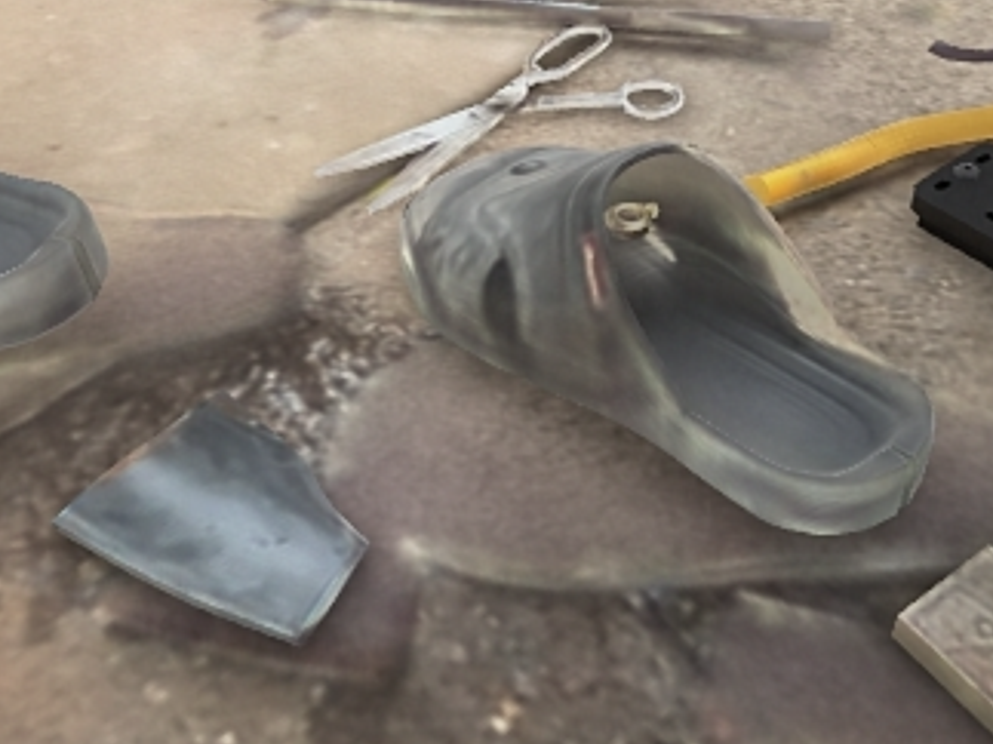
Prompt: Which object has the greater depth, the yellow hose at (x=902, y=136) or the grey sandal at (x=723, y=388)?
Response: the yellow hose

Prompt: Set the gripper width for the grey sandal at (x=723, y=388): how wide is it, in inches?
Response: 4.2 inches

Prompt: Tell me how far into the scene the long metal rod sits, measured from the camera. (Unit: inches)
Response: 26.7 inches

